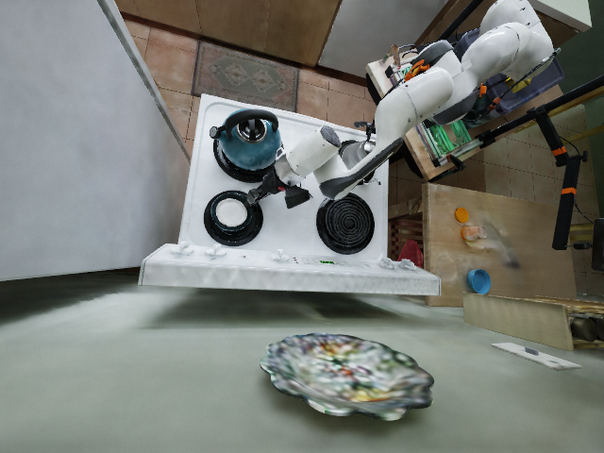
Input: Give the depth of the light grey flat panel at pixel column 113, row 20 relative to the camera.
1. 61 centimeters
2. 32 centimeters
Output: 1
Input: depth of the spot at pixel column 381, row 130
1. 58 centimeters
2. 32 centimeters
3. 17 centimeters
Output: 1
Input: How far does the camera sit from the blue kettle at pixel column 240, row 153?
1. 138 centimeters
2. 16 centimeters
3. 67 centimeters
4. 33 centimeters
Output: 3
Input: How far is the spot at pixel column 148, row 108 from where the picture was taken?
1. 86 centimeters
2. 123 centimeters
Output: 1
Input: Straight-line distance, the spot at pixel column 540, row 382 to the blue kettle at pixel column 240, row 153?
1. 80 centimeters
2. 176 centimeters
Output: 1
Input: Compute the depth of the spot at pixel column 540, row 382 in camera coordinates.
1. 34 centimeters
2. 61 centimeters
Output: 1
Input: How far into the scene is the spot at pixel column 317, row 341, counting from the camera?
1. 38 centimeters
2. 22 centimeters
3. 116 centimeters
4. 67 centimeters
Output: 1
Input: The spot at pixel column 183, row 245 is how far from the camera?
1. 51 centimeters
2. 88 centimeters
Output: 1
